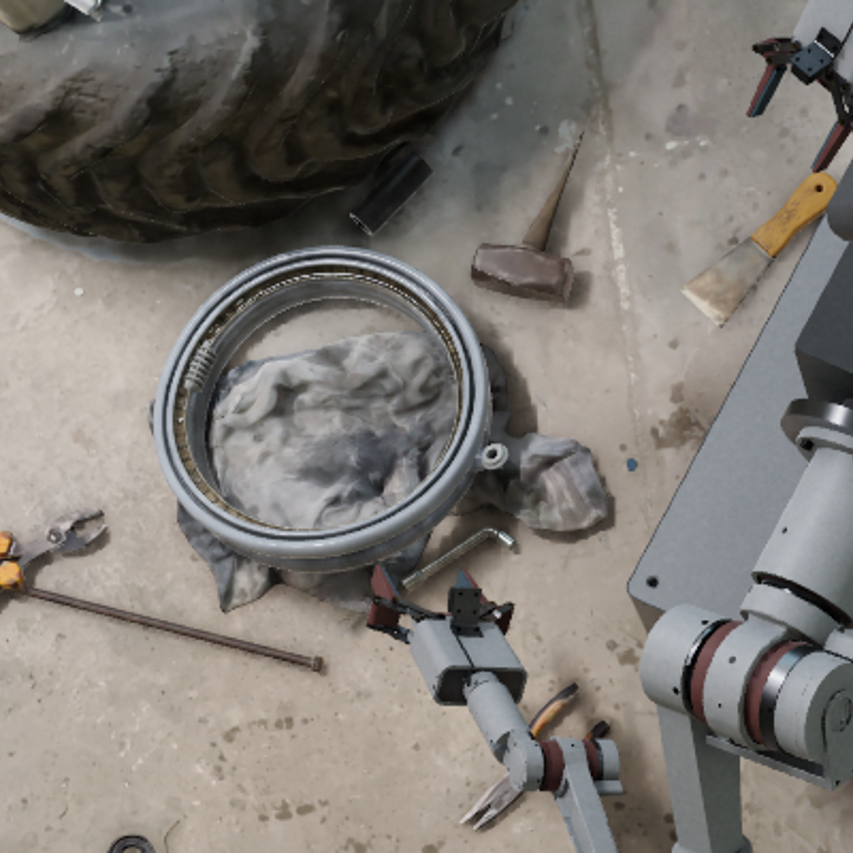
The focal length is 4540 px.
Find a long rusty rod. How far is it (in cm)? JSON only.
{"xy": [139, 617], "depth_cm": 450.3}
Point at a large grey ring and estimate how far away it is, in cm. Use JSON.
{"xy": [233, 314], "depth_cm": 455.5}
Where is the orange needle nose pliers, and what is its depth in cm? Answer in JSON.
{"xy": [508, 796], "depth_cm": 437.9}
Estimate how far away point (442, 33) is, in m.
4.414
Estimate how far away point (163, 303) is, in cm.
462.2
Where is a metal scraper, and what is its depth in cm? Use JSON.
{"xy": [753, 261], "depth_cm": 451.7}
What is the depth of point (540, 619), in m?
4.441
